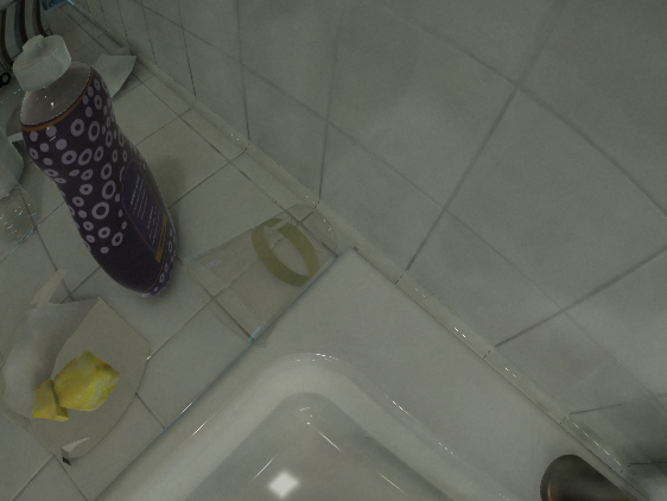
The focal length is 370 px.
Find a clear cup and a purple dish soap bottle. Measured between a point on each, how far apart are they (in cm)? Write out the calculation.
Clear cup: at (240, 289), depth: about 23.9 cm
Purple dish soap bottle: at (71, 129), depth: about 14.3 cm
Offset across the image: about 10.9 cm
Depth offset = 23.9 - 14.3 = 9.6 cm
Distance = sqrt(offset across the image^2 + depth offset^2) = sqrt(10.9^2 + 9.6^2) = 14.5 cm
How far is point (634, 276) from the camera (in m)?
0.172
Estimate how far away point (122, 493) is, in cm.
22.3
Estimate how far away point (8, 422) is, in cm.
22.1
